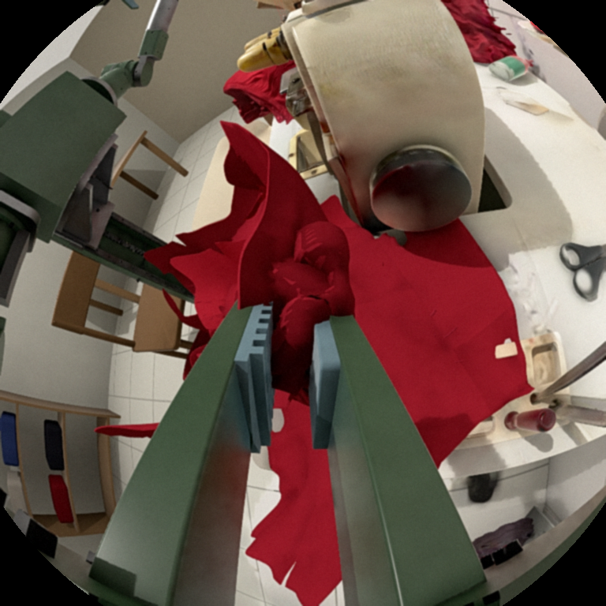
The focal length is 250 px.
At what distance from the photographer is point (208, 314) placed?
0.22m

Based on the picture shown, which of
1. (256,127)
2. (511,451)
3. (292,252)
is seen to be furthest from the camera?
(256,127)

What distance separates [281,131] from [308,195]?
421 mm

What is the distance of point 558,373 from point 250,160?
0.28m

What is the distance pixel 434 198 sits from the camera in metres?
0.15

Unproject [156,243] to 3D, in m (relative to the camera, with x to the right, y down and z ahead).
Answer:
(-0.454, -0.185, 0.668)

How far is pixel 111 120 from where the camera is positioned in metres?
0.30

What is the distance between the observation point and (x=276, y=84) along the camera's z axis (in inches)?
13.75

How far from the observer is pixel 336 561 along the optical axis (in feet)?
0.26

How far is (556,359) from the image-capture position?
0.12 metres

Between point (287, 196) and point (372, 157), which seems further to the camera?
point (372, 157)

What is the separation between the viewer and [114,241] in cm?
53.5

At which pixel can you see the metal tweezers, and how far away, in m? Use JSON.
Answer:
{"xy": [562, 413], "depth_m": 0.094}

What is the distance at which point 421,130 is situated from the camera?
0.409 feet

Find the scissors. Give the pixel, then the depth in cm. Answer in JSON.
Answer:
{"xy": [585, 287], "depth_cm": 11.2}

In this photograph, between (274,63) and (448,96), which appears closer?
(448,96)

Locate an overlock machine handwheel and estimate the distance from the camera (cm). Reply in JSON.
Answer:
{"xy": [416, 194], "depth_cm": 15.1}

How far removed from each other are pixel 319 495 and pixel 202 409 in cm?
16.5

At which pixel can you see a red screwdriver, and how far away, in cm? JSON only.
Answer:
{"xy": [515, 420], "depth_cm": 11.0}

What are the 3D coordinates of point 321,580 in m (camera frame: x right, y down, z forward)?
(0.009, 0.140, 0.069)

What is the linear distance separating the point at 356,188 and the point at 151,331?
1046 millimetres
